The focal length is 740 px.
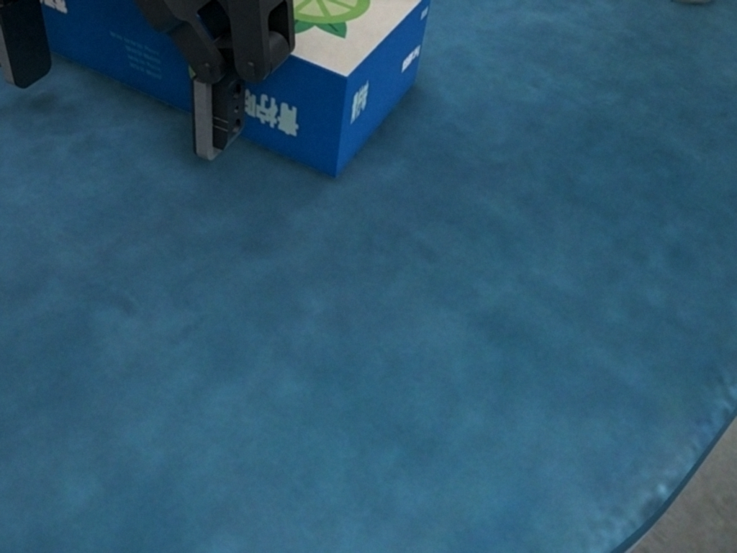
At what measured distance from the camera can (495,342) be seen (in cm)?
26.7

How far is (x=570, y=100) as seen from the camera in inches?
15.48

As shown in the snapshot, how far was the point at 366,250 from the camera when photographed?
292 mm

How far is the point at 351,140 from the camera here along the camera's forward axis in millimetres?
321

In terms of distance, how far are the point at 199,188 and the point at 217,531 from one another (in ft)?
0.488

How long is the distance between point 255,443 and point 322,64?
149 mm

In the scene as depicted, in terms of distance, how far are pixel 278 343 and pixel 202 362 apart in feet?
0.086

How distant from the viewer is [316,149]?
1.032ft

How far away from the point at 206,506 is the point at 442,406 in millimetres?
81

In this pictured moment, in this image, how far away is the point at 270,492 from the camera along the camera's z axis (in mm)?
215

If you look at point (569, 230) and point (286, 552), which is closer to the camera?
point (286, 552)

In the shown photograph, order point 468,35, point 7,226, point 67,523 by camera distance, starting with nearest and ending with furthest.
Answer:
point 67,523 → point 7,226 → point 468,35

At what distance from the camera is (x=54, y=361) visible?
237 mm

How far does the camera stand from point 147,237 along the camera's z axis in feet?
0.923

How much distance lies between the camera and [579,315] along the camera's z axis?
282 mm

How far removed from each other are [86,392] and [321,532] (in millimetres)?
85

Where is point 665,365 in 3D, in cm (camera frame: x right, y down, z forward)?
(10.8, 3.2, 27.0)

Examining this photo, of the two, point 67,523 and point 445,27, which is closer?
point 67,523

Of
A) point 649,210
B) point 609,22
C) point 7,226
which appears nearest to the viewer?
point 7,226

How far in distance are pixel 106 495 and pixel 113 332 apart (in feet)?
0.195

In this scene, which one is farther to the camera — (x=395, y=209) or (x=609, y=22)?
(x=609, y=22)

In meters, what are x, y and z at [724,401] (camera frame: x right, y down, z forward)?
(0.125, 0.044, 0.261)

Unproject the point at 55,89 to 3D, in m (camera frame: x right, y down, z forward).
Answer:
(-0.144, -0.086, 0.340)
